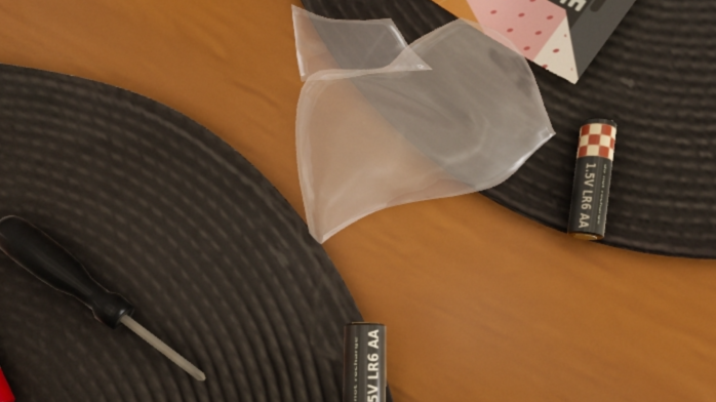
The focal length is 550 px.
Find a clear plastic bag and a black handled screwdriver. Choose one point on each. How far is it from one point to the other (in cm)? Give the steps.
Clear plastic bag: pixel (445, 83), depth ~ 23.3 cm
Black handled screwdriver: pixel (50, 270), depth ~ 22.0 cm
Difference across the image ~ 17.9 cm
Depth difference = 23.3 - 22.0 = 1.3 cm
Distance = sqrt(difference across the image**2 + depth difference**2) = sqrt(17.9**2 + 1.3**2) = 17.9 cm
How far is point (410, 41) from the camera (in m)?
0.25
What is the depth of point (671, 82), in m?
0.24
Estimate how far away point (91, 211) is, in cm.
23.9
